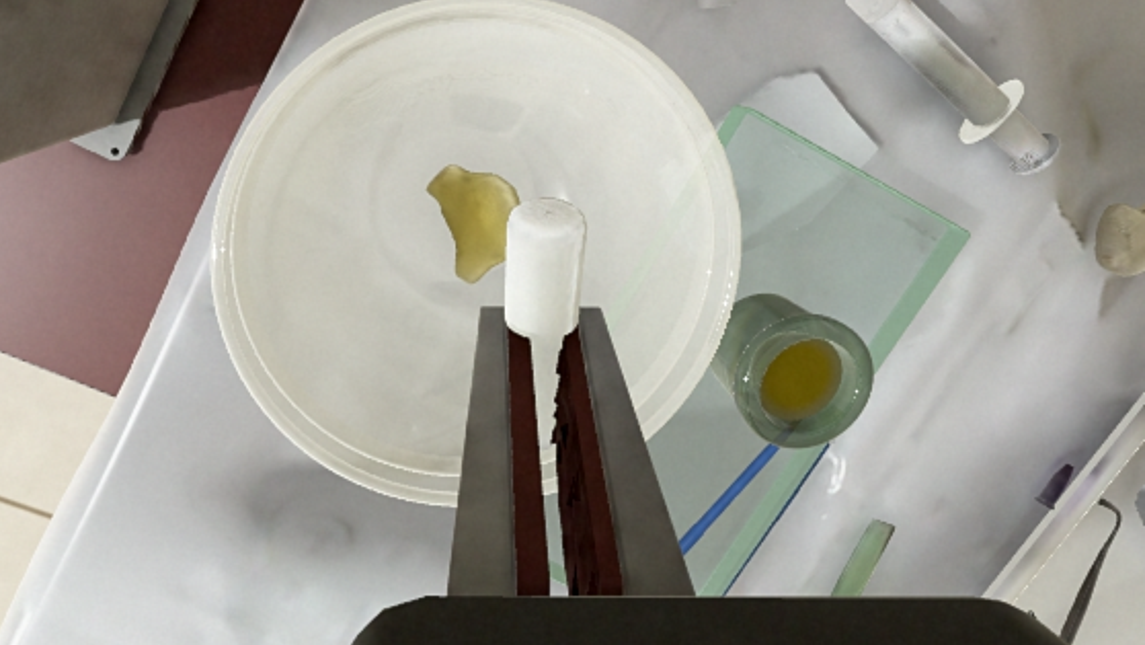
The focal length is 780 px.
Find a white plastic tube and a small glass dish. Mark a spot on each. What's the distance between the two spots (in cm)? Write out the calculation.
White plastic tube: pixel (977, 87), depth ≈ 21.5 cm
Small glass dish: pixel (778, 381), depth ≈ 20.6 cm
Gap in the image plane ≈ 9.8 cm
Depth gap = 21.5 − 20.6 = 0.9 cm
Total distance = √(gap in the image plane² + depth gap²) = √(9.8² + 0.9²) = 9.8 cm
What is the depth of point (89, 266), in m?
0.665
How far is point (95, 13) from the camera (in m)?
0.475
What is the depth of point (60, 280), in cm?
66.5
